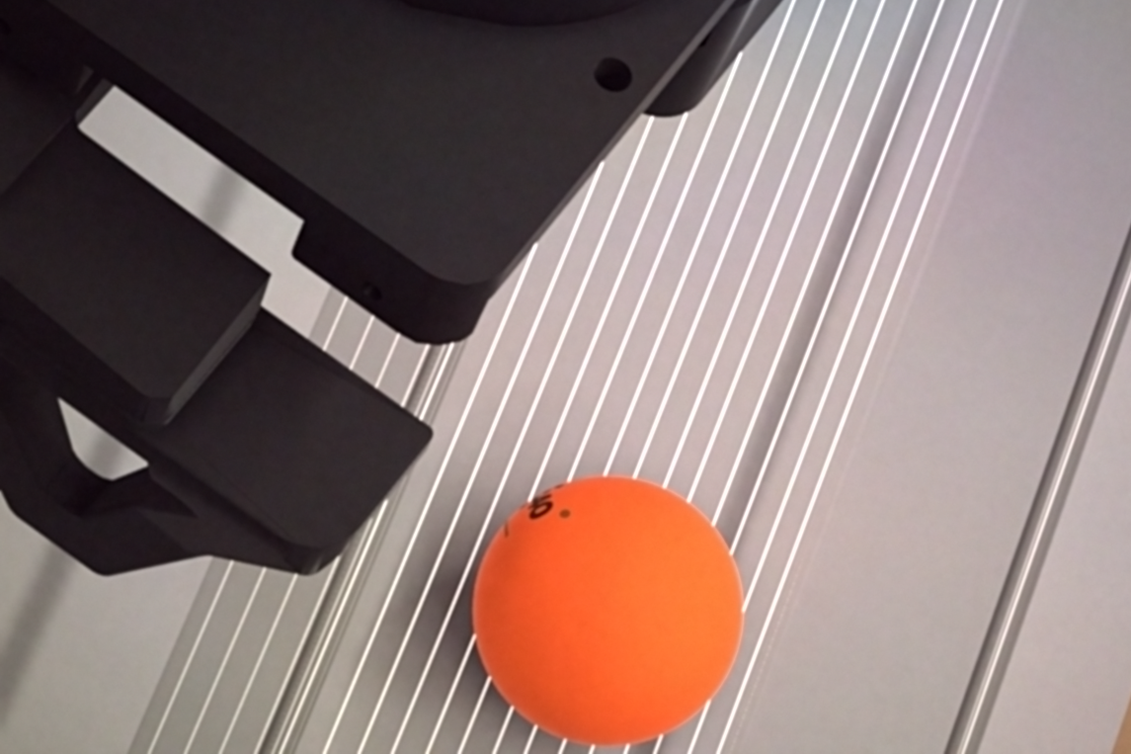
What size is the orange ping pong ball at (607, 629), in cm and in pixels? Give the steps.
Actual size ≈ 4.0 cm
Endpoints: (607, 475), (607, 745)
Apparent size = 745 - 475 = 270 px
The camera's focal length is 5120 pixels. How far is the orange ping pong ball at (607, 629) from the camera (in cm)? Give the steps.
Depth = focal length · actual size / apparent size = 5120 · 4.0 / 270 = 75.9 cm
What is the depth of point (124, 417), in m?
0.506
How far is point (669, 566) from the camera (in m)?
0.753
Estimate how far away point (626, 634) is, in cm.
75.0
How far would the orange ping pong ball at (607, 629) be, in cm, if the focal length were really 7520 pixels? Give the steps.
Depth = focal length · actual size / apparent size = 7520 · 4.0 / 270 = 111.4 cm
